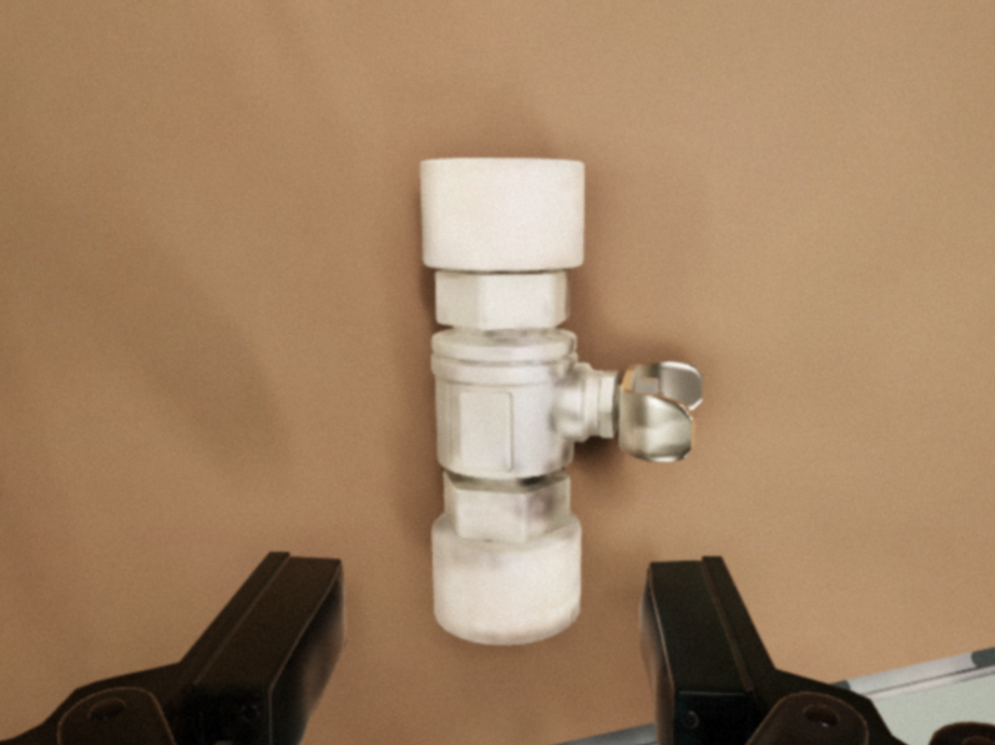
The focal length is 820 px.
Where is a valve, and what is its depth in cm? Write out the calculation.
Pixel: (515, 307)
Edge pixels: (557, 159), (572, 622)
Apparent size = √((572 − 557)² + (622 − 159)²) = 463 px
Real size ≈ 9.9 cm
Depth = focal length × real size ÷ apparent size = 820 × 9.9 ÷ 463 = 17.5 cm
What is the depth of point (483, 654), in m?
0.21
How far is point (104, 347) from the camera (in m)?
0.20
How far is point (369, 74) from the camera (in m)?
0.18
